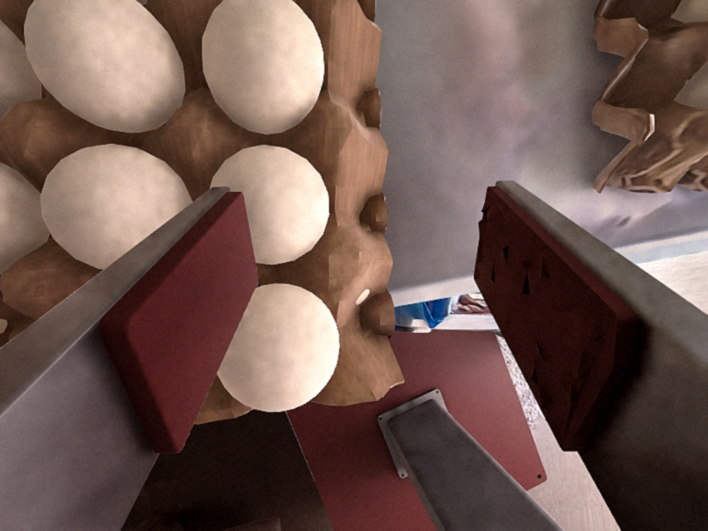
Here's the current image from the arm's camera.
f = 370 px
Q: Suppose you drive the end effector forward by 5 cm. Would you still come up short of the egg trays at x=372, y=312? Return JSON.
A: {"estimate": true}
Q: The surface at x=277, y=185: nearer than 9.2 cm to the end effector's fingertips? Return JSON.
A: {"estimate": true}
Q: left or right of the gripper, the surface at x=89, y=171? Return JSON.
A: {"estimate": "left"}
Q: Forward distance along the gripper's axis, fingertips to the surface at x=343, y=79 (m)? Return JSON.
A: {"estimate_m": 0.102}
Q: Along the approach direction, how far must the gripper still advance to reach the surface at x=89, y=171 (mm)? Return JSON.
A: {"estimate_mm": 30}
